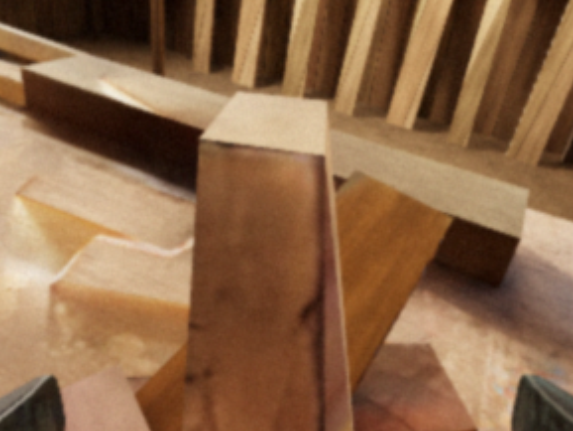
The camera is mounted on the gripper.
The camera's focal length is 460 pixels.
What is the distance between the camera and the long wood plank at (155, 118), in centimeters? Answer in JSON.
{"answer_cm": 56.1}

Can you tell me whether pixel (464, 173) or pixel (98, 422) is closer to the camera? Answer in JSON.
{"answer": "pixel (98, 422)"}

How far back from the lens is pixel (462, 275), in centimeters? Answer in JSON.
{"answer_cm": 46.4}

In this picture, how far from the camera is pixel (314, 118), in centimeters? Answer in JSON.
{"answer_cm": 12.9}

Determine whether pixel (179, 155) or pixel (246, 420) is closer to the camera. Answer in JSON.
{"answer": "pixel (246, 420)"}

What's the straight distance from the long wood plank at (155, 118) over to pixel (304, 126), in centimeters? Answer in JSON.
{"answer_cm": 47.7}

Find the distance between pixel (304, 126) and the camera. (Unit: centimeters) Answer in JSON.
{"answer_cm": 12.3}

